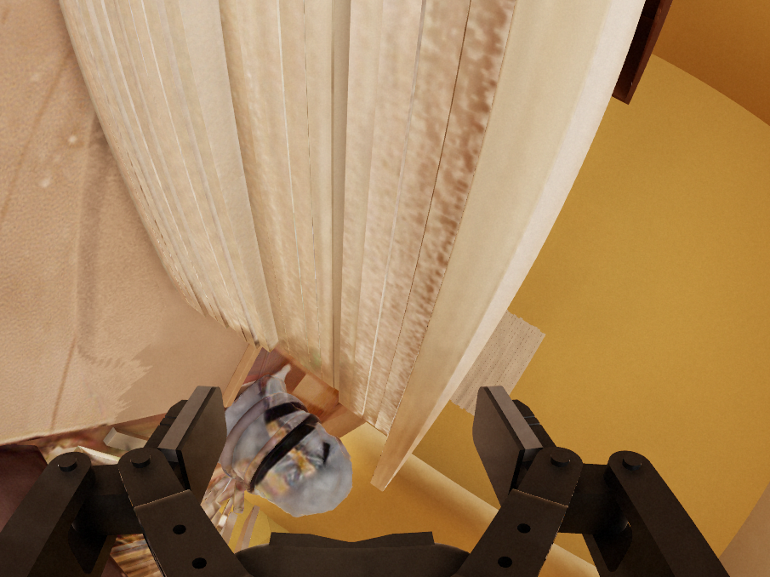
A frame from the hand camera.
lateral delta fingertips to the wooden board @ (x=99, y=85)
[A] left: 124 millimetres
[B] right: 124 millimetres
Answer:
[A]
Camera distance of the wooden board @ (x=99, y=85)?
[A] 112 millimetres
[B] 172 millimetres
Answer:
[B]
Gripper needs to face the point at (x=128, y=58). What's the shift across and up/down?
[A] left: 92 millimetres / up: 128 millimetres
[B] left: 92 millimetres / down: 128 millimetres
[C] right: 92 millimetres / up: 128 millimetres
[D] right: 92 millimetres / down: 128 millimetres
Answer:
[A]
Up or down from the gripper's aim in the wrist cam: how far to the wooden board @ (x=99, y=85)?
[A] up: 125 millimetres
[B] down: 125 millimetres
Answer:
[A]
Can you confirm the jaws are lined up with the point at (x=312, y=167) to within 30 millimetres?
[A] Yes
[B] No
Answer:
[B]
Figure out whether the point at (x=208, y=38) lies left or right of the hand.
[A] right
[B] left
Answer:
[B]
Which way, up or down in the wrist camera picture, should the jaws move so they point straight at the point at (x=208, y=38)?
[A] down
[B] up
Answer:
[B]
